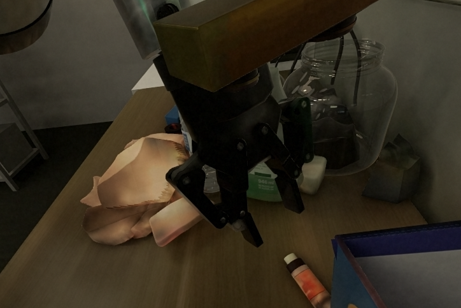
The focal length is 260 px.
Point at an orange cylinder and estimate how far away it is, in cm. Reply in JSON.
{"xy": [296, 266], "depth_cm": 31.4}
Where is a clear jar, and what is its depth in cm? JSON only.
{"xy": [336, 73], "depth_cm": 36.8}
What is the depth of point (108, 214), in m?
0.419
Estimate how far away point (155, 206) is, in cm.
43.1
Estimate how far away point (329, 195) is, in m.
0.417
